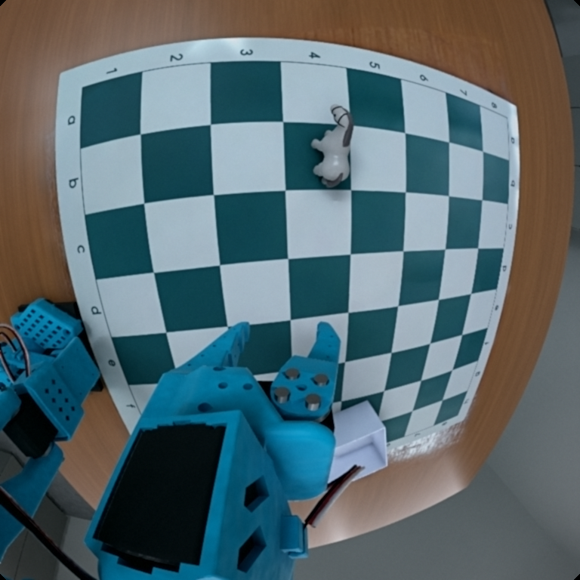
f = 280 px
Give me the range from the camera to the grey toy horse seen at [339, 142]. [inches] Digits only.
6.6
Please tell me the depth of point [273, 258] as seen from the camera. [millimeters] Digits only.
231
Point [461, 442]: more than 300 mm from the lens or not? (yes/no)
yes
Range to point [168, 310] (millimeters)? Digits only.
227
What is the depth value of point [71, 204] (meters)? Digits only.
0.177
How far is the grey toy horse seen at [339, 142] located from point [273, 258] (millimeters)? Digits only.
108
